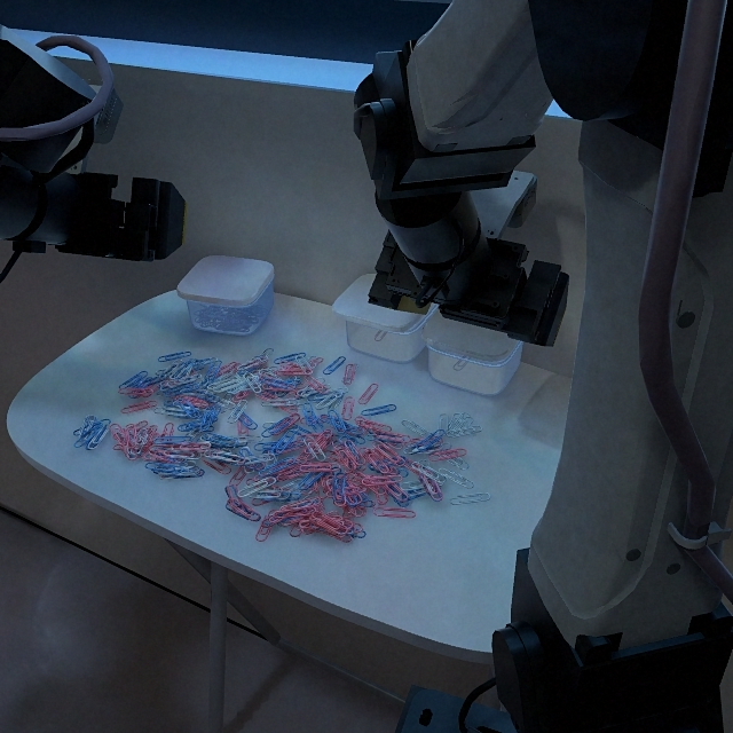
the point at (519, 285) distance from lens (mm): 566
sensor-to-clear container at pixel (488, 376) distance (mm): 677
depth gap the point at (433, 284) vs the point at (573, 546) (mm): 242
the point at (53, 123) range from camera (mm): 460
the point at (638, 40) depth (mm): 177
